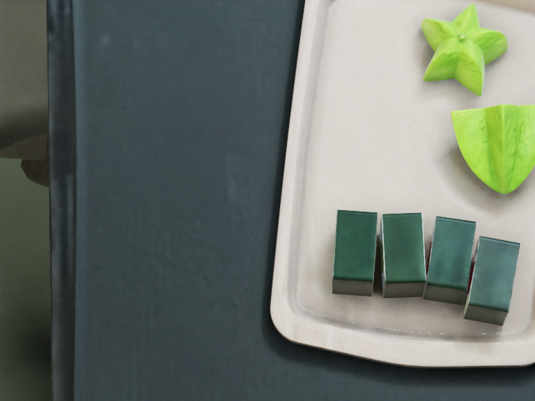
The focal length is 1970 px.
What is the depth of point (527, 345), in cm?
102.3
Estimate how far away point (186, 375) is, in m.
1.04
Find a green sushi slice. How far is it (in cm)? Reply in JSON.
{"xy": [458, 248], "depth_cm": 101.2}
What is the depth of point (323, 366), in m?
1.04
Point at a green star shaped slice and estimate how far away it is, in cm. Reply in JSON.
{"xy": [457, 43], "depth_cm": 105.1}
